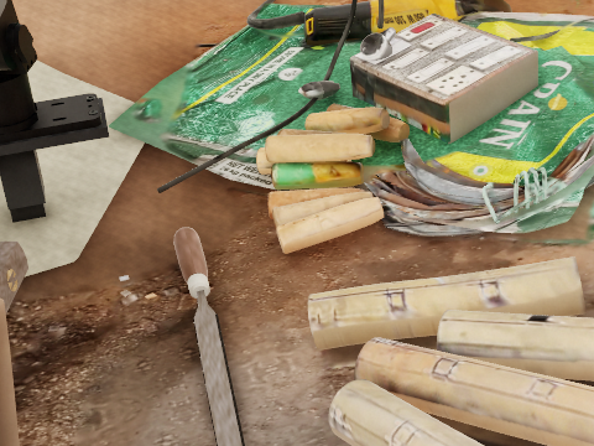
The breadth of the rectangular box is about 0.20 metres.
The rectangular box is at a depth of 1.52 metres.
